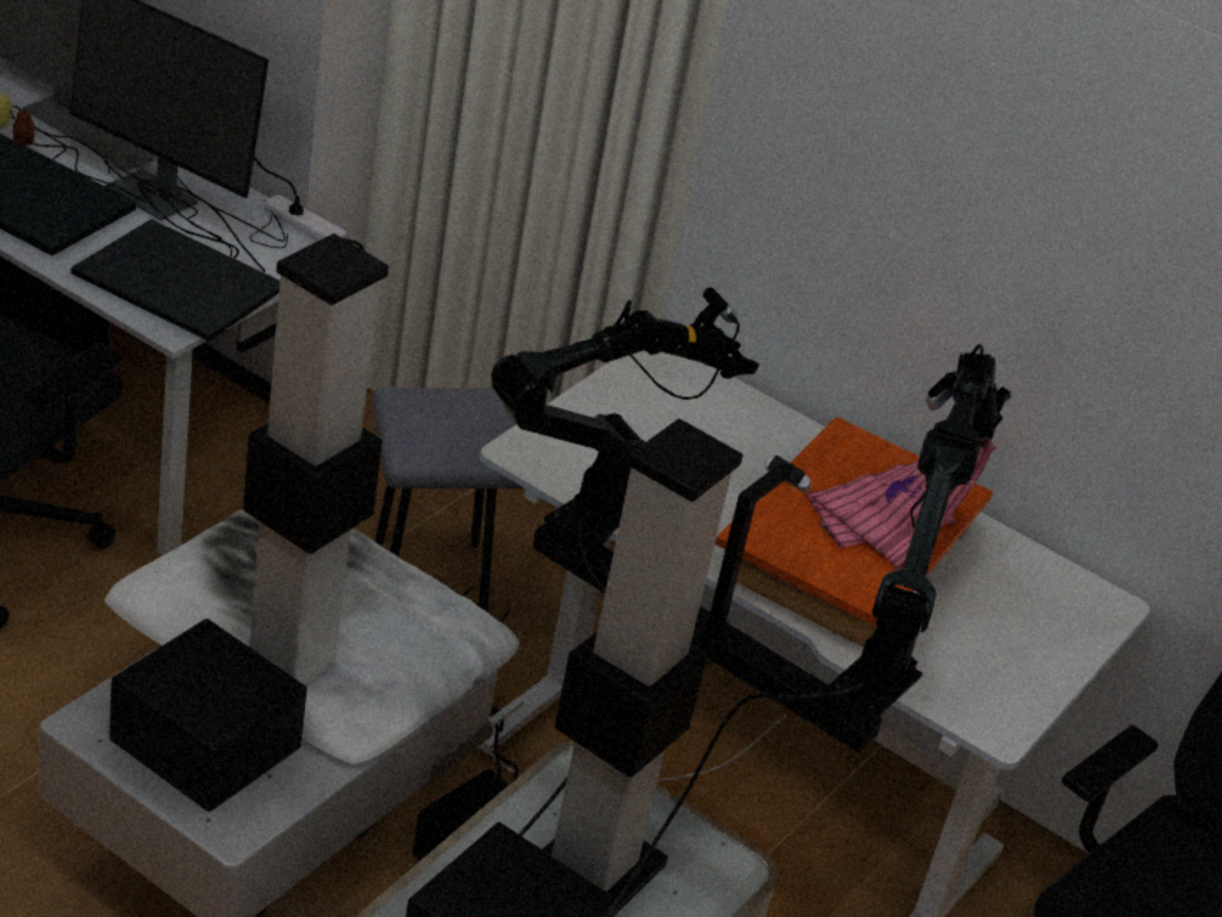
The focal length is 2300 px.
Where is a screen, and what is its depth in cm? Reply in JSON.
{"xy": [162, 103], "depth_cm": 512.9}
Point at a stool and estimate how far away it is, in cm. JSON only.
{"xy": [454, 433], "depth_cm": 508.2}
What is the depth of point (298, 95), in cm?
523.1
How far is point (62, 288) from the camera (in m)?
4.951
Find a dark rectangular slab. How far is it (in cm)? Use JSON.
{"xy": [214, 285], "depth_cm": 501.4}
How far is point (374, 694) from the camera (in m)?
4.356
